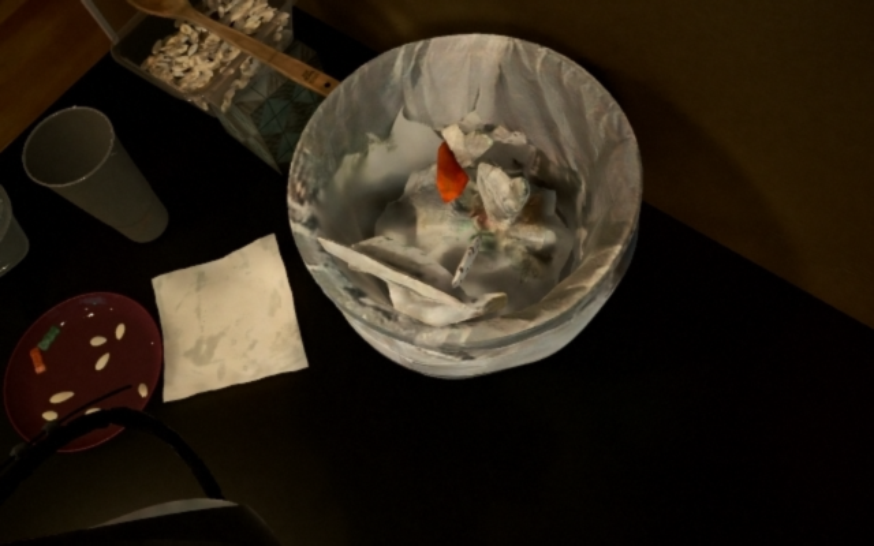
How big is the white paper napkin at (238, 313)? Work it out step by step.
Physical size ≈ 16.1 cm
Edges: (162, 332), (293, 300)
Size in pixels = √((293 − 162)² + (332 − 300)²) = 135 px
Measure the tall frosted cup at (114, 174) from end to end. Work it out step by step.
Physical size ≈ 16.5 cm
Edges: (35, 127), (163, 204)
Size in pixels = √((163 − 35)² + (204 − 127)²) = 149 px
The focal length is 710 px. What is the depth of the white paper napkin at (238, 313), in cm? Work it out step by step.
Distance from the camera = focal length × physical size ÷ size in pixels = 710 × 16.1 ÷ 135 = 84.7 cm
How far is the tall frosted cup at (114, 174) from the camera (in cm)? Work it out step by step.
Distance from the camera = focal length × physical size ÷ size in pixels = 710 × 16.5 ÷ 149 = 78.6 cm
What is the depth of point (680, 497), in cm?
70.6
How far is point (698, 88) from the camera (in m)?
0.633
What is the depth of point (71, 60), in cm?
197.3
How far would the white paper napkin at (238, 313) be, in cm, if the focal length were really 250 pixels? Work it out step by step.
Distance from the camera = focal length × physical size ÷ size in pixels = 250 × 16.1 ÷ 135 = 29.8 cm
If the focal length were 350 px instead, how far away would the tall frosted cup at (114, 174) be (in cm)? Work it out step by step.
Distance from the camera = focal length × physical size ÷ size in pixels = 350 × 16.5 ÷ 149 = 38.8 cm
